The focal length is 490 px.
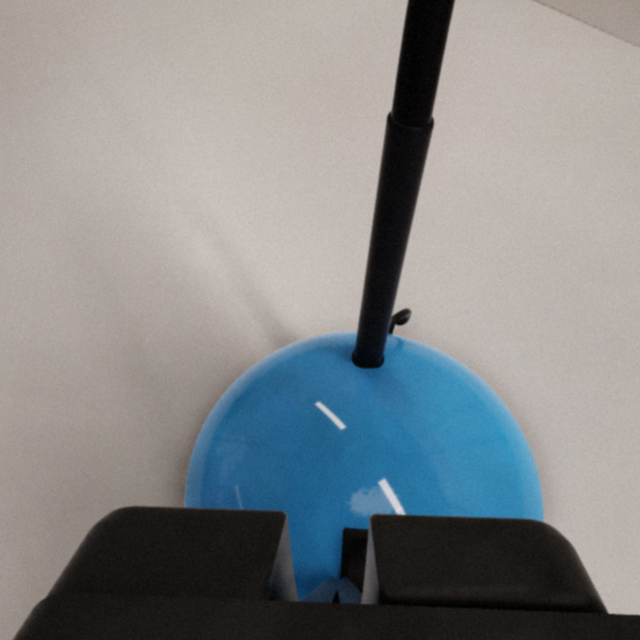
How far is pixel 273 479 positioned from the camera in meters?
0.172

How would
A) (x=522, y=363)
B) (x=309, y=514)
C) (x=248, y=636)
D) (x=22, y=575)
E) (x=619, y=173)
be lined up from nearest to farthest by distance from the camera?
(x=248, y=636) < (x=309, y=514) < (x=22, y=575) < (x=522, y=363) < (x=619, y=173)

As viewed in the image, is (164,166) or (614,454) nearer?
(614,454)

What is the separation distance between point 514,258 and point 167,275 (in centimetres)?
20.0

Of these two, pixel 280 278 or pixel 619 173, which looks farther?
pixel 619 173

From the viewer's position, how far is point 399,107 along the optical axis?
0.119m

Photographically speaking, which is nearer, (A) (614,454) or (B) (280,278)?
(A) (614,454)

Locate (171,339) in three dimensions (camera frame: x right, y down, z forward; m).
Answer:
(-0.077, 0.010, 0.260)

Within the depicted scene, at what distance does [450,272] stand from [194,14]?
1.330ft

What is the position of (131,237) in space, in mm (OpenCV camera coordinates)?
(-116, -50, 308)

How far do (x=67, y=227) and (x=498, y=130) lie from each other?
0.987ft

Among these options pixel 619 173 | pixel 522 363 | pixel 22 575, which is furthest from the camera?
pixel 619 173

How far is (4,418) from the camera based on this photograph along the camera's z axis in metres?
0.237

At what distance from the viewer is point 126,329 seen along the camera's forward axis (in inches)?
10.44

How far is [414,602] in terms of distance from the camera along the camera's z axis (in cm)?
4.1

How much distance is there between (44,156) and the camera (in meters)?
0.366

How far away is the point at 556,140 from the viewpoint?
34.5cm

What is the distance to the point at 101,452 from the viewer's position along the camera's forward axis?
0.223m

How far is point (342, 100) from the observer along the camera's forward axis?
0.391 meters

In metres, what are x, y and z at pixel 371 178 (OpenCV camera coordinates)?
(0.034, -0.094, 0.331)

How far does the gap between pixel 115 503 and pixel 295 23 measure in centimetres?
45.3

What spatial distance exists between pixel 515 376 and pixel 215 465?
0.144m

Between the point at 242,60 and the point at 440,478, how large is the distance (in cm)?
40.5
